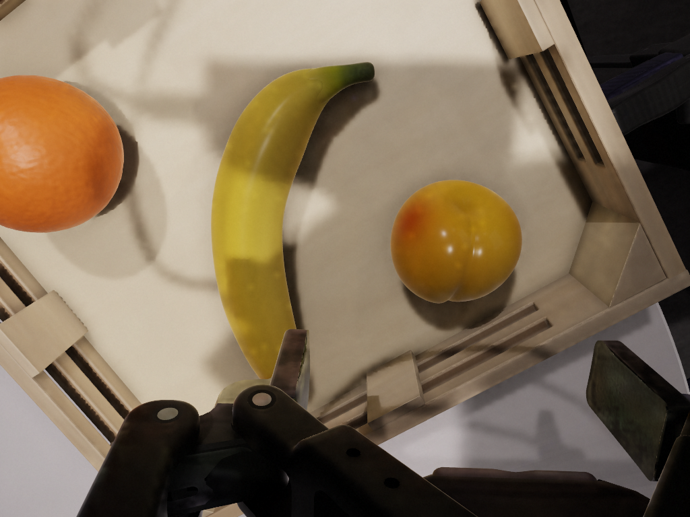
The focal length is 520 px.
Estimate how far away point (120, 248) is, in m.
0.287
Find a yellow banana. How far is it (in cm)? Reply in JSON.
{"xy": [270, 131], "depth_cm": 23.1}
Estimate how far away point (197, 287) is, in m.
0.293
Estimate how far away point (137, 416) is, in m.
0.103
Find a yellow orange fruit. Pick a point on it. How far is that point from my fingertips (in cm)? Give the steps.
Where the fingertips would meet: pixel (442, 343), depth: about 17.0 cm
Yellow orange fruit: pixel (453, 235), depth: about 22.1 cm
Forward = object depth - fingertip depth = 22.1 - 17.0 = 5.1 cm
Right of the fingertips: about 1.4 cm
Down from the fingertips: about -3.8 cm
Total distance = sqrt(forward^2 + right^2 + down^2) = sqrt(5.1^2 + 1.4^2 + (-3.8)^2) = 6.5 cm
